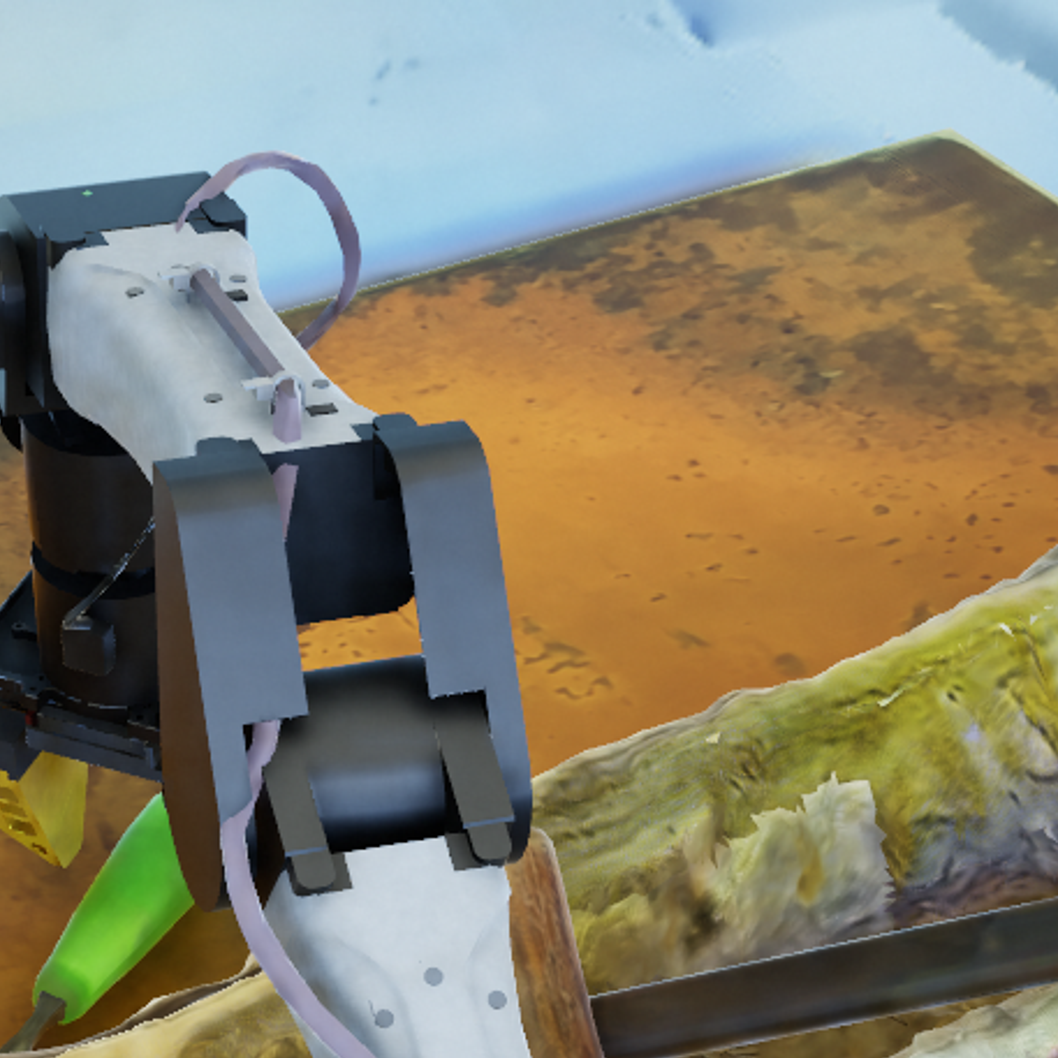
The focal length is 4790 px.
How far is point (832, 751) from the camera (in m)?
1.629
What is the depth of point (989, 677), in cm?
166.1
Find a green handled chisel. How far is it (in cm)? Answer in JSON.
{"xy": [119, 936], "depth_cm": 166.1}
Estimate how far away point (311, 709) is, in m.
1.321
